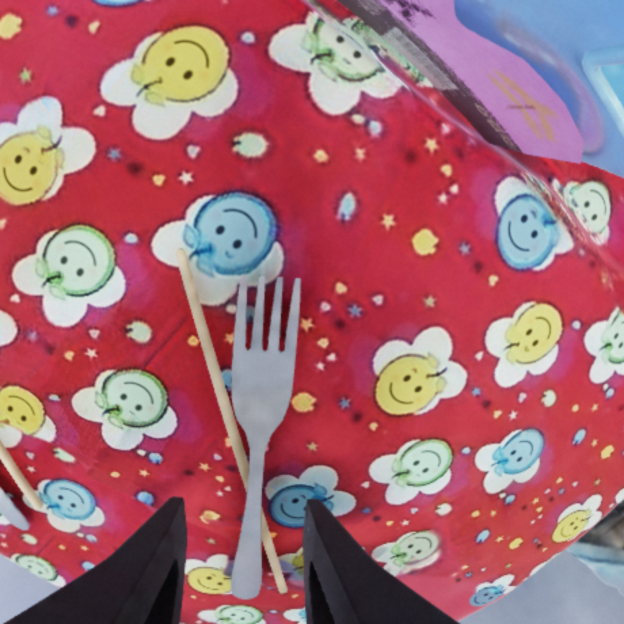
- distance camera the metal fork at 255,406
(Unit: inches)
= 6.7
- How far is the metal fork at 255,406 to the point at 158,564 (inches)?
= 4.1
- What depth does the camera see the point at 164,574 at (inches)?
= 2.9
